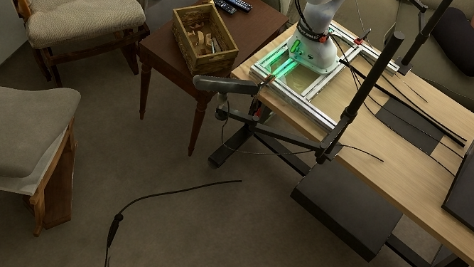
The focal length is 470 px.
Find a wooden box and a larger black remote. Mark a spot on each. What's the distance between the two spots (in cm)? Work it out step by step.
Wooden box: pixel (209, 10), depth: about 212.3 cm
Larger black remote: pixel (246, 9), depth: about 226.9 cm
Offset in the image plane: about 17.5 cm
Depth offset = 226.9 - 212.3 = 14.6 cm
Distance = sqrt(offset in the image plane^2 + depth offset^2) = sqrt(17.5^2 + 14.6^2) = 22.8 cm
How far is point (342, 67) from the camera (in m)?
1.889
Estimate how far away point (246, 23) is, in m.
2.243
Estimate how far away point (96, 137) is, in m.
2.354
